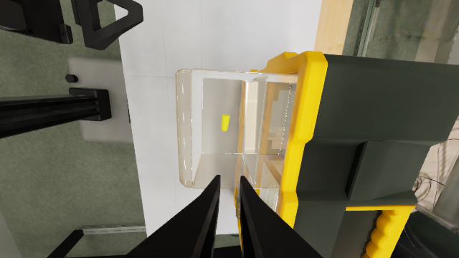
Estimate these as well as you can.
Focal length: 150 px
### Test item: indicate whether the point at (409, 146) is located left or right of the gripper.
Confirmed: right.

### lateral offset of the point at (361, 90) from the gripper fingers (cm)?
Something like 10.4cm right.

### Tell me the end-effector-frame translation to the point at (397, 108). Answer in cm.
It's 14.1cm right, 4.7cm up and 4.0cm forward.

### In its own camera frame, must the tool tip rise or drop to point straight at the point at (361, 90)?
Up, in its own frame.

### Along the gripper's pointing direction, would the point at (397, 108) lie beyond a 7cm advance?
nope

